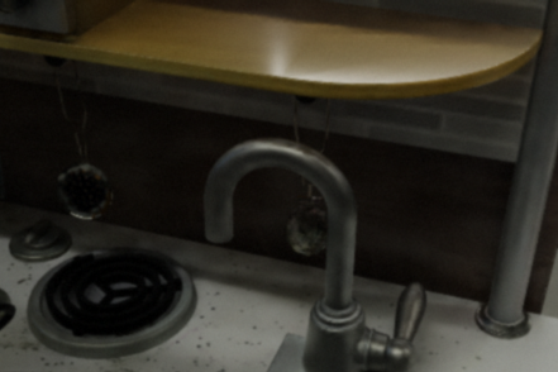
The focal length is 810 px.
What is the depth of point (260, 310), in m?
0.667
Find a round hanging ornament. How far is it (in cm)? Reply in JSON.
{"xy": [313, 234], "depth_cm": 63.2}
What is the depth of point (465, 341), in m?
0.644
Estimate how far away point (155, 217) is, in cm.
74.1
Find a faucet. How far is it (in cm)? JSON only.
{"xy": [234, 163], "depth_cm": 49.9}
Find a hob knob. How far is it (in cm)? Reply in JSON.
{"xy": [38, 235], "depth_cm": 71.6}
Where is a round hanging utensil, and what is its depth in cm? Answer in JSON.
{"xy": [95, 210], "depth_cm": 67.0}
